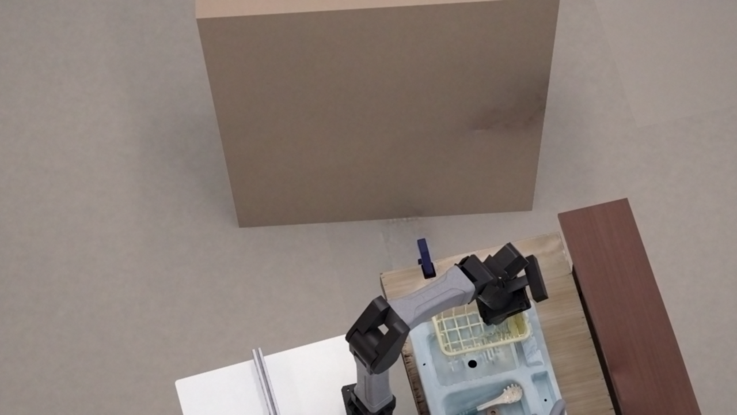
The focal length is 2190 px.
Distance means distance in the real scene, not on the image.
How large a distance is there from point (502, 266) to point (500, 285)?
0.059 meters

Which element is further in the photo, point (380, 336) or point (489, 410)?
point (489, 410)

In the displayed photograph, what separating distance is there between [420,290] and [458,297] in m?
0.082

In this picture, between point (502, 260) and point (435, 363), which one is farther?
point (435, 363)

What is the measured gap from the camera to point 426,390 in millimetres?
4473

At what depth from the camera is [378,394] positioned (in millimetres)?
4309

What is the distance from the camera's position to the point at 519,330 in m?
4.484

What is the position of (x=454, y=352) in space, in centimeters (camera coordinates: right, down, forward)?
(17.4, 29.2, 442.6)

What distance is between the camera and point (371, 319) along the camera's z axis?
412.5cm

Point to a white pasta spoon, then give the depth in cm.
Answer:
(514, 396), 448.5 cm

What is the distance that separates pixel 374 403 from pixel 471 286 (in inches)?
12.79

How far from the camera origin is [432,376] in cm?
448.8

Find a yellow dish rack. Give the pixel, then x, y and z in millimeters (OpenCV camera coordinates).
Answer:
(519, 324), at (308, 238, 4478)

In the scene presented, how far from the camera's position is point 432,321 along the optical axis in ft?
14.643

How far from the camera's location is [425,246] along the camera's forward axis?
4675mm

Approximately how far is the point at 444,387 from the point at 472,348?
4.28 inches

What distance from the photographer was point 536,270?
4.340 meters

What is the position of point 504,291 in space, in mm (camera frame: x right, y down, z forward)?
(268, 167, 4335)
